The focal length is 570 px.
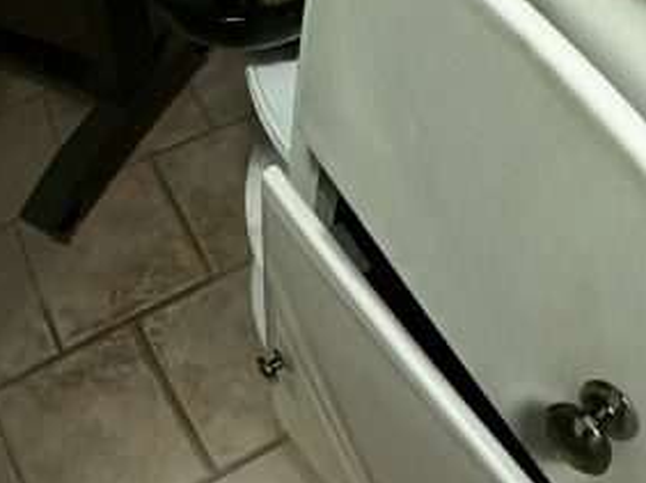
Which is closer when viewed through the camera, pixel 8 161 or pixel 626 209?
pixel 626 209

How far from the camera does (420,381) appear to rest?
10.49 inches

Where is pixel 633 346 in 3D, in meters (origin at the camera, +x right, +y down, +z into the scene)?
(0.090, 0.032, 0.147)

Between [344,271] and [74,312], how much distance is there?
2.645ft

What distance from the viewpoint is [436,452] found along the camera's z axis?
30.0 cm

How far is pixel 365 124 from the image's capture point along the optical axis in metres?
0.237

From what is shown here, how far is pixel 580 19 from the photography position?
0.442 feet

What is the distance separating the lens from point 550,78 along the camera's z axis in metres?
0.135

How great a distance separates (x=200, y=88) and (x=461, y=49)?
1136mm

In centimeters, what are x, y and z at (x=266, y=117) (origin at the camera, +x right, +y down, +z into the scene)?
(-4.2, -8.9, 40.6)

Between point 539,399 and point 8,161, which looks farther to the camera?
point 8,161

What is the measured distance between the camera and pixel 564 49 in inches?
5.20

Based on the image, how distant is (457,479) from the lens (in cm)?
29.6

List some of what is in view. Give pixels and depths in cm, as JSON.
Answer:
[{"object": "cabinet door", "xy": [314, 328], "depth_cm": 37.9}]

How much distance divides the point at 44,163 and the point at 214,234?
411 millimetres

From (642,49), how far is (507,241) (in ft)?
0.265

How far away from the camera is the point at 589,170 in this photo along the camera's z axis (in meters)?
0.136

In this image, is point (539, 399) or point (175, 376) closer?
point (539, 399)
